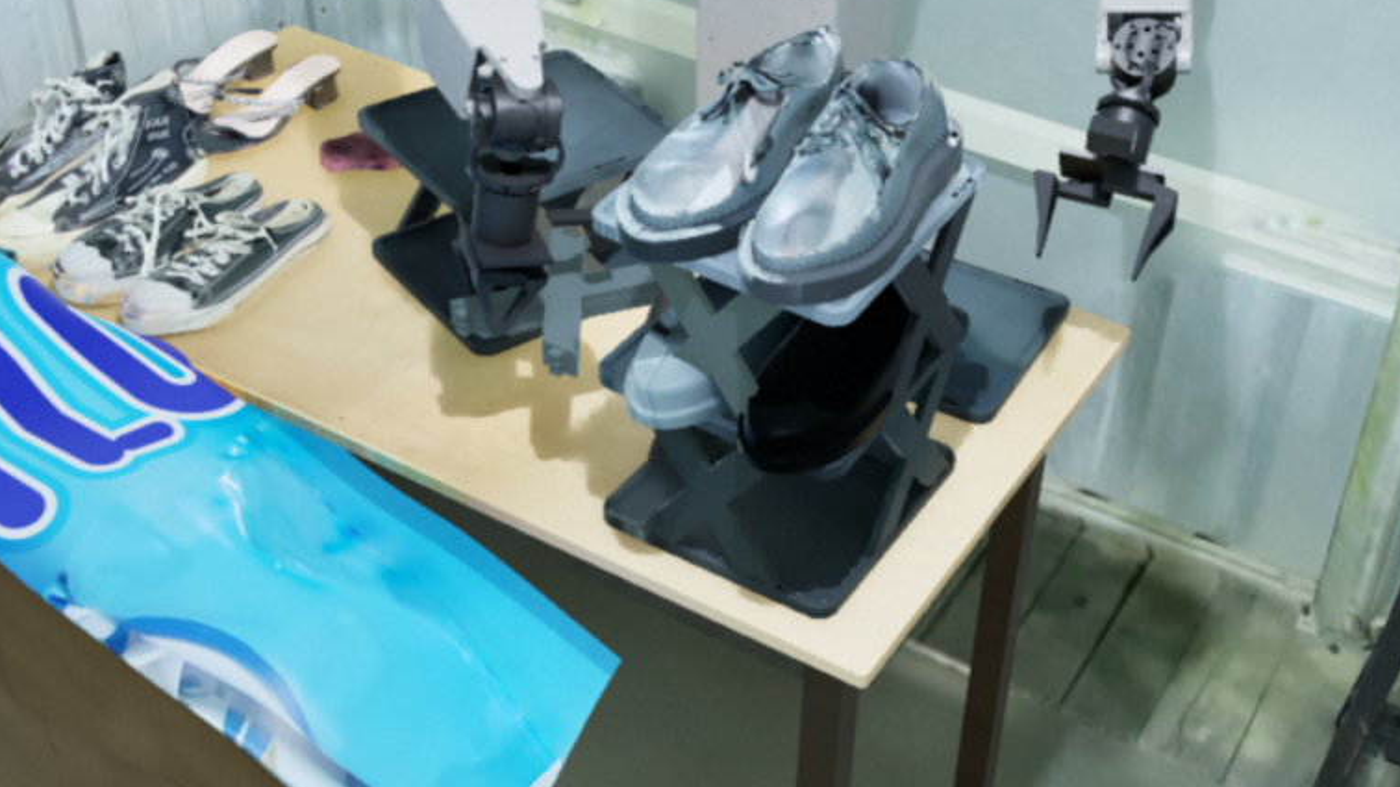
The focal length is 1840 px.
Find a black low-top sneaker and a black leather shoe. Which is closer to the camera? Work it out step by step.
Black low-top sneaker: pixel (275, 237), depth ≈ 198.6 cm
Black leather shoe: pixel (813, 215), depth ≈ 143.4 cm
Comparison: 143.4 < 198.6
Closer: black leather shoe
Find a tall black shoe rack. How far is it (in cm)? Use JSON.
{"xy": [843, 528], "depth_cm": 171.2}
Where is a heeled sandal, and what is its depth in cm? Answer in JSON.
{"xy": [221, 139], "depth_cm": 219.8}
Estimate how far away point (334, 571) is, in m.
1.735
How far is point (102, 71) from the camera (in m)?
2.078
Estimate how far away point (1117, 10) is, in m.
1.813
